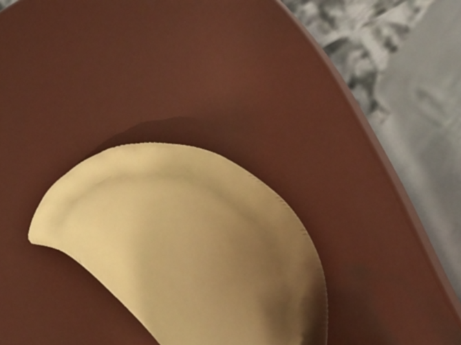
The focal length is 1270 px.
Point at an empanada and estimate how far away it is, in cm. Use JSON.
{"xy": [189, 206], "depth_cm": 30.6}
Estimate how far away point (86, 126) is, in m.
0.34
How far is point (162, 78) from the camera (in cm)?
34.0
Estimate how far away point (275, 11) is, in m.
0.34
